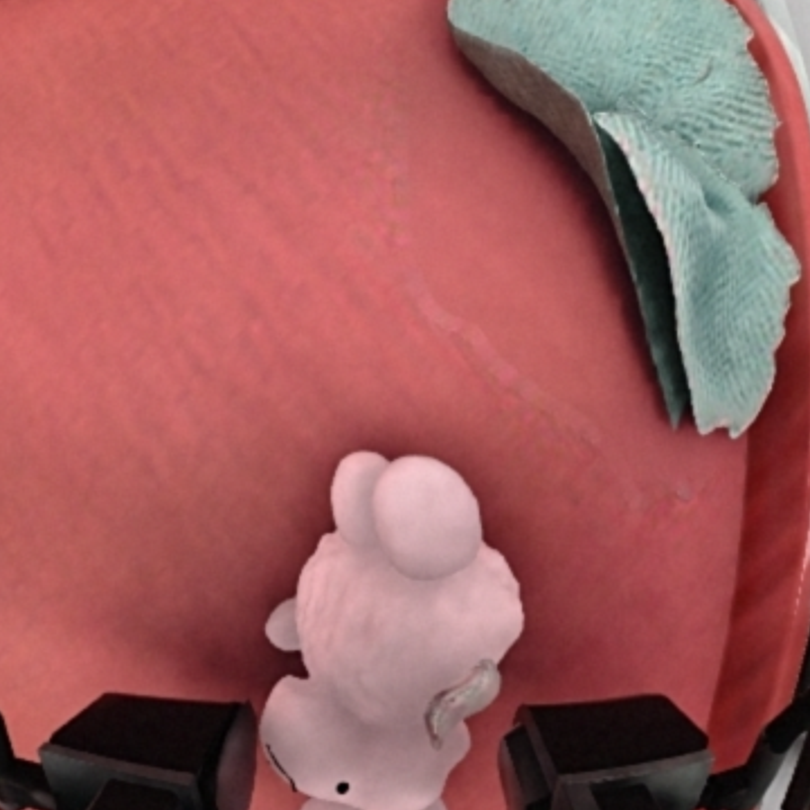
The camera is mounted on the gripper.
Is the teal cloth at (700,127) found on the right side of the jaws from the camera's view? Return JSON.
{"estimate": true}
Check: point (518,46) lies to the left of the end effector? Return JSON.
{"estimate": false}
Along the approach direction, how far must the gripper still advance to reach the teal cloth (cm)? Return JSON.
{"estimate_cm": 2.3}
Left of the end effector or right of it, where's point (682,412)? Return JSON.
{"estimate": "right"}
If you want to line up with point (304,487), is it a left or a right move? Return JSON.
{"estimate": "left"}
